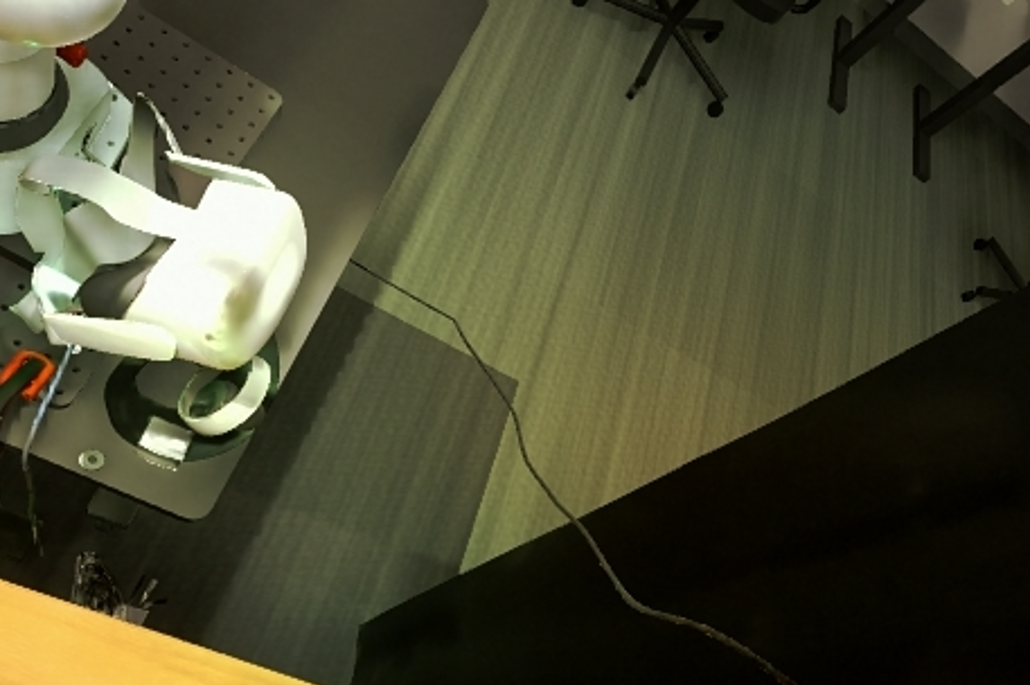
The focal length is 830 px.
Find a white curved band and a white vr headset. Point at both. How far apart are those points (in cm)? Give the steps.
White curved band: pixel (226, 408), depth ~ 71.0 cm
White vr headset: pixel (219, 280), depth ~ 64.3 cm
Gap in the image plane ~ 10.2 cm
Depth gap = 71.0 - 64.3 = 6.7 cm
Straight-line distance = sqrt(gap in the image plane**2 + depth gap**2) = sqrt(10.2**2 + 6.7**2) = 12.2 cm
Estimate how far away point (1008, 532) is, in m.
0.508
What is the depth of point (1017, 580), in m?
0.495
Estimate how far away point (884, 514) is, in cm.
59.8
